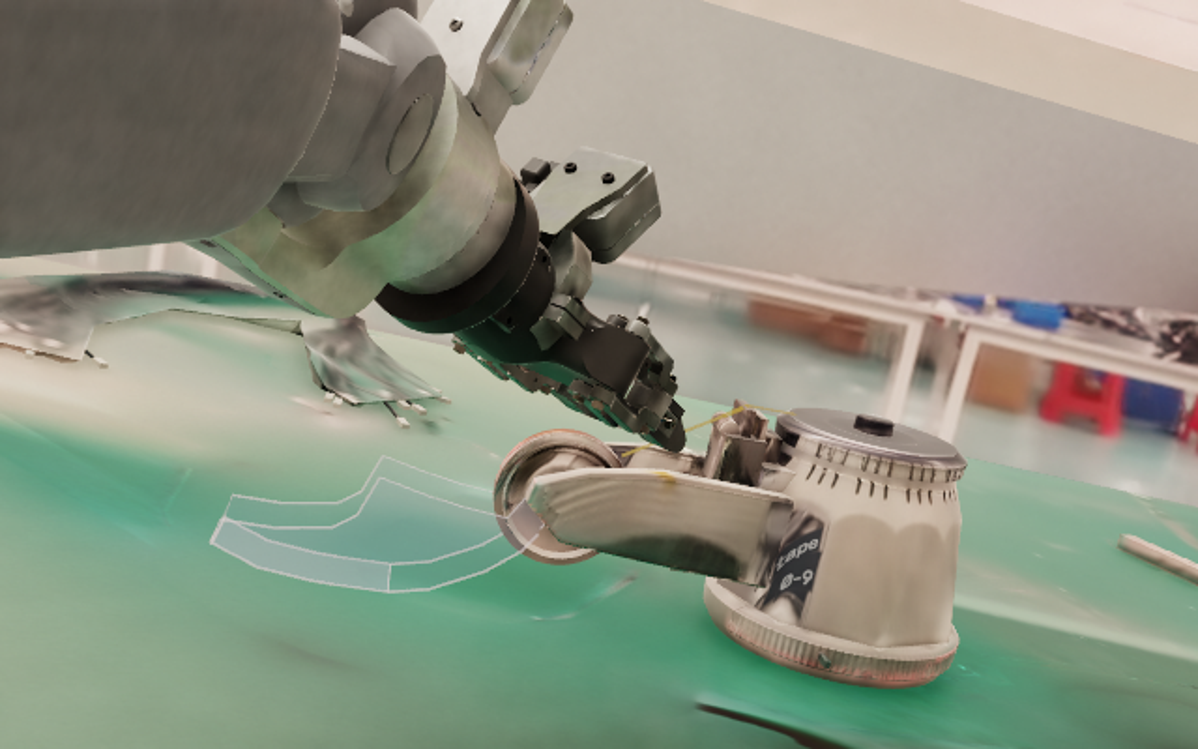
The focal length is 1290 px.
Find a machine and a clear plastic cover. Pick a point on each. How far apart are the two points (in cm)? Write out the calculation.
Machine: at (867, 532), depth ≈ 76.5 cm
Clear plastic cover: at (446, 519), depth ≈ 76.6 cm
Gap across the image ≈ 24.9 cm
Depth gap = 76.6 - 76.5 = 0.1 cm
Straight-line distance = sqrt(gap across the image^2 + depth gap^2) = sqrt(24.9^2 + 0.1^2) = 24.9 cm
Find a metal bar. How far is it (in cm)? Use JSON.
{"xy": [1154, 557], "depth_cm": 121.3}
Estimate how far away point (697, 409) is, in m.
1.524
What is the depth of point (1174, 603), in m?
1.095
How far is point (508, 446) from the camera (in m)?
1.173
